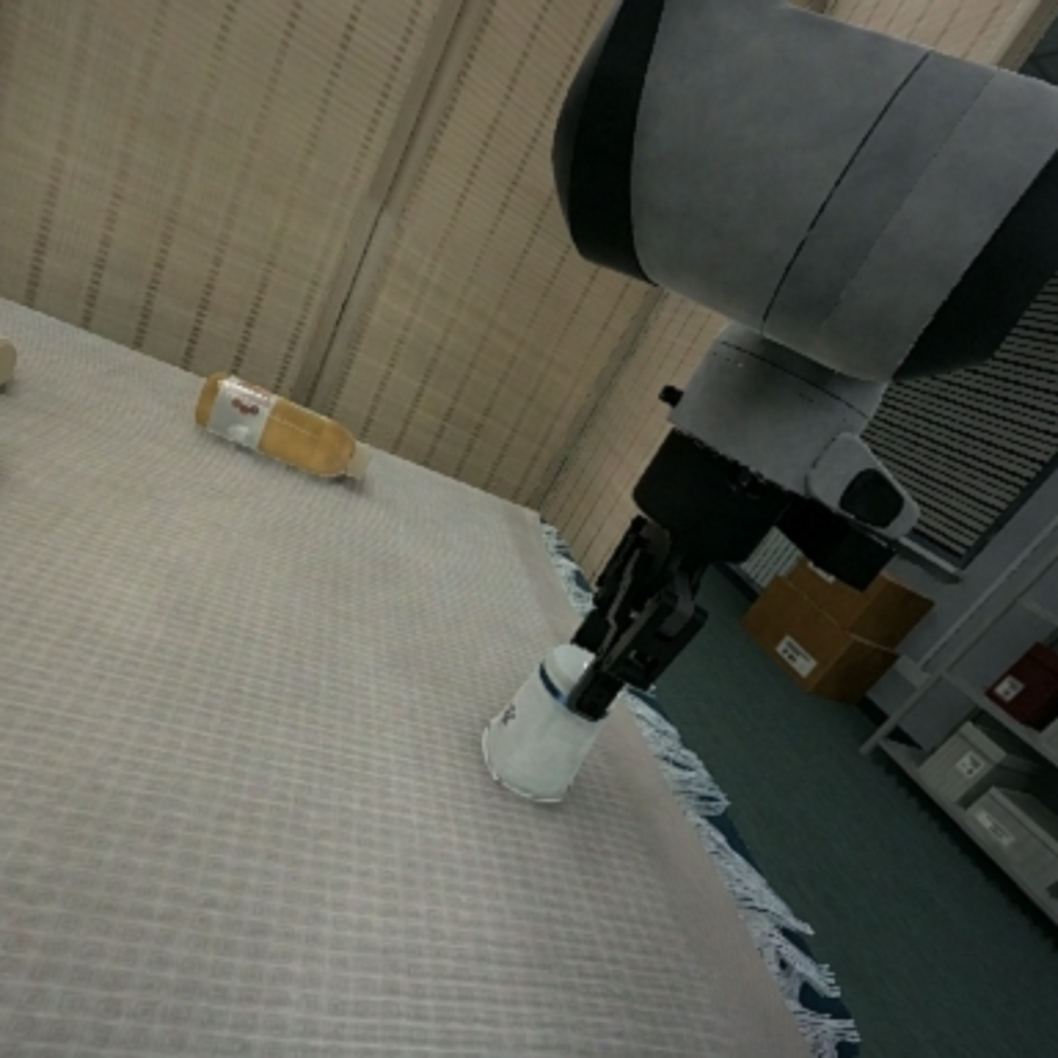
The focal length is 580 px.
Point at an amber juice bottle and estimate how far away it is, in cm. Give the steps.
Pixel: (227, 403)
Opposite edges: (263, 454), (286, 399)
Apparent size = sqrt((286 - 263)^2 + (454 - 399)^2) = 60 px
Real size: about 6.2 cm
Depth = focal length * real size / apparent size = 580 * 6.2 / 60 = 59.9 cm
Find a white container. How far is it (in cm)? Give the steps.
Pixel: (555, 742)
Opposite edges: (511, 790), (583, 650)
Apparent size = sqrt((583 - 511)^2 + (790 - 650)^2) = 157 px
Real size: about 10.0 cm
Depth = focal length * real size / apparent size = 580 * 10.0 / 157 = 36.9 cm
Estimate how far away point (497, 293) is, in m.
0.943
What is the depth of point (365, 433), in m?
0.985
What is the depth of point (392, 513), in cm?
65.5
